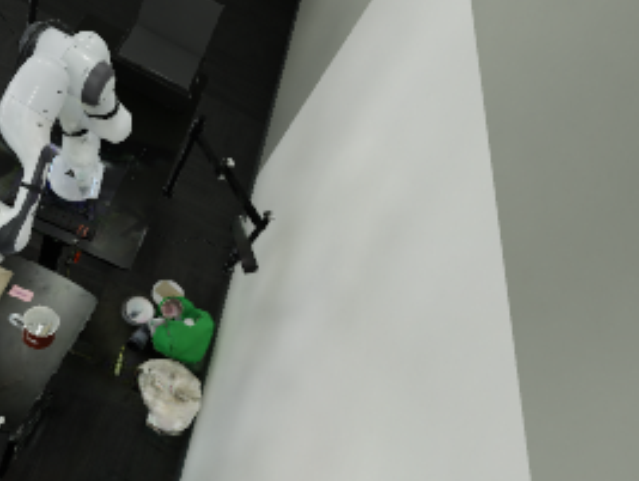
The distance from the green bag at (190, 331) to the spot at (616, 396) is 7 feet.
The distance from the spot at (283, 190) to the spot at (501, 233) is 6 feet.
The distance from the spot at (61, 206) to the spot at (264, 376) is 3 feet.
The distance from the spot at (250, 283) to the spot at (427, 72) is 4 feet.
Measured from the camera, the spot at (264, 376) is 6 feet away.
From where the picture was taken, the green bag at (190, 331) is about 8 feet away.
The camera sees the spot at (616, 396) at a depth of 2 feet.
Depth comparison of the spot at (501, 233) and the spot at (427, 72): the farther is the spot at (427, 72).
